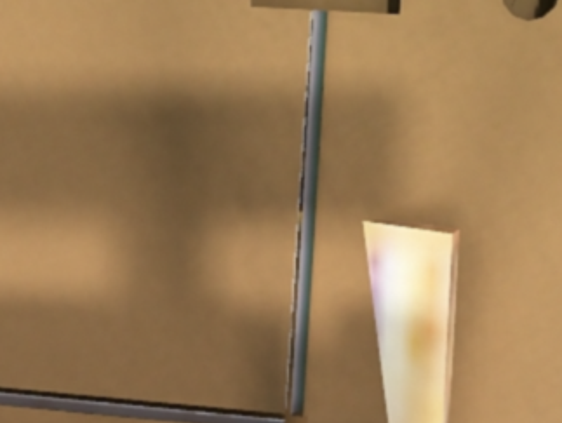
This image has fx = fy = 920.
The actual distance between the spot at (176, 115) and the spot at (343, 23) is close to 4 cm.
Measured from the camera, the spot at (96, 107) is 20 cm away.
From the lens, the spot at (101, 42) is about 20 cm away.
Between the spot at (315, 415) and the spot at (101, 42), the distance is 9 cm.
